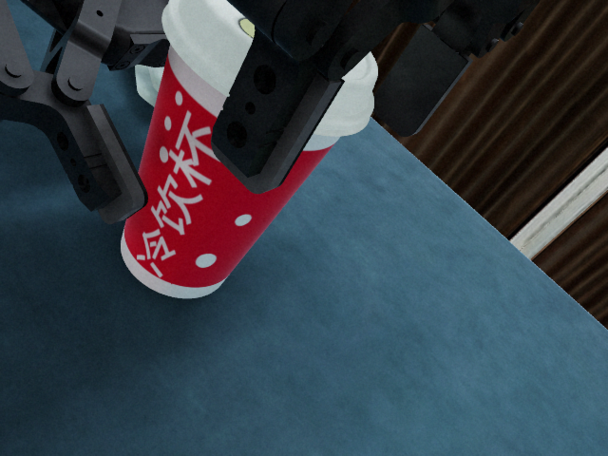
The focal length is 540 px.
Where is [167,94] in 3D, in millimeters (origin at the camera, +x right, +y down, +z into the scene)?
(-46, -45, 181)

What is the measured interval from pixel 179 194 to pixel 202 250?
0.092 feet

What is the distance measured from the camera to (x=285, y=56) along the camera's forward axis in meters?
0.113

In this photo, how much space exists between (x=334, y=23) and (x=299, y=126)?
1.26 inches

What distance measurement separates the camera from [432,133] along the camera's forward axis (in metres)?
0.947

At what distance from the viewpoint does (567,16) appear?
2.582 ft

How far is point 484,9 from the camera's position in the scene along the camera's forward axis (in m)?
0.173

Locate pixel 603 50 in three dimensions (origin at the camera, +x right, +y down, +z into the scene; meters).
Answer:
(0.439, -0.260, 0.785)

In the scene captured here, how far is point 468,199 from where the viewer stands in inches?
38.13

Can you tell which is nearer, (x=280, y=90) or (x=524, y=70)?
(x=280, y=90)

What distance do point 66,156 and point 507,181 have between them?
86.1 cm

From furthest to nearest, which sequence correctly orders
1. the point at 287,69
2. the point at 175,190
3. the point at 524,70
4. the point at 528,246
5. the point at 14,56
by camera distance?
the point at 528,246 > the point at 524,70 > the point at 175,190 > the point at 14,56 > the point at 287,69

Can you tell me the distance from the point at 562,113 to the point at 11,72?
0.854 m

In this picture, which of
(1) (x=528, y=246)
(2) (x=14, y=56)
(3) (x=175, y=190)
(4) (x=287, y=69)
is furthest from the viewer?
(1) (x=528, y=246)

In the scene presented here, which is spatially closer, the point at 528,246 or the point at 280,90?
the point at 280,90

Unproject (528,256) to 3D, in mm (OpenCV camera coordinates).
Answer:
(393, 49, 937)

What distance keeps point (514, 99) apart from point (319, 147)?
780 mm

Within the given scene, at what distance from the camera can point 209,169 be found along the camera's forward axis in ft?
0.599

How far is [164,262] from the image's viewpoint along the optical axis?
21.9cm

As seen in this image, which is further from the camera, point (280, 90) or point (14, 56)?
point (14, 56)

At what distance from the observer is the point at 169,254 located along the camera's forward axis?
0.707 ft

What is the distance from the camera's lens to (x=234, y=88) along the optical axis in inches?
4.92

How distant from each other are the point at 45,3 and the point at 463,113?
2.647 ft
